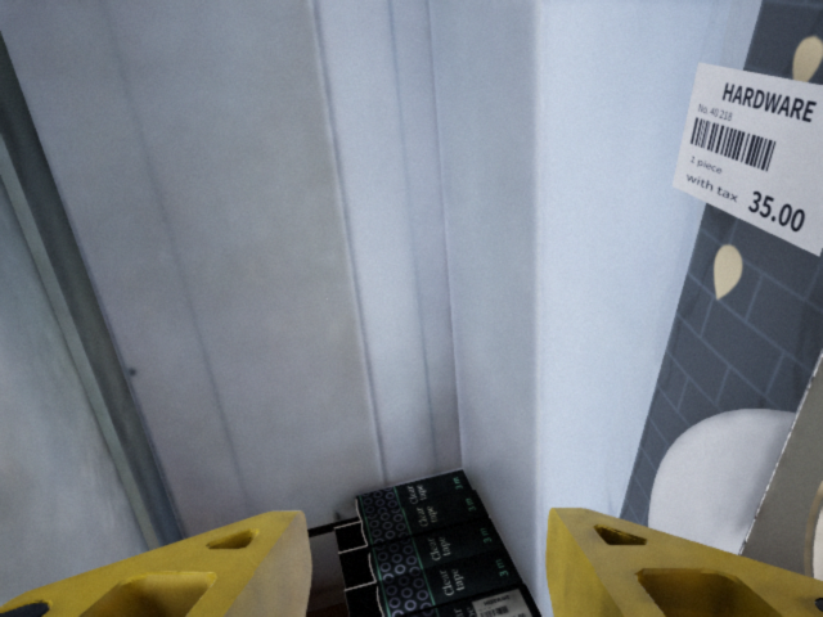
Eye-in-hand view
aligned with the spot at pixel <701, 144> within 40 millimetres?
No
How far does the hand have to reach forward to get level with the spot at pixel <701, 144>? Measure in mm.
56
Left or right: where is the spot at pixel <794, 514> relative to the jaws?
right
remaining fingertip advance to the spot at pixel <794, 514>? Measure in mm.
14
Please report the left/right offset of the spot at pixel <787, 476> from the gripper. Measure in mm. Count right as positive.
+66
How much more must the gripper move forward for its fingers to be level with the spot at pixel <787, 476>? Measure in mm.
17
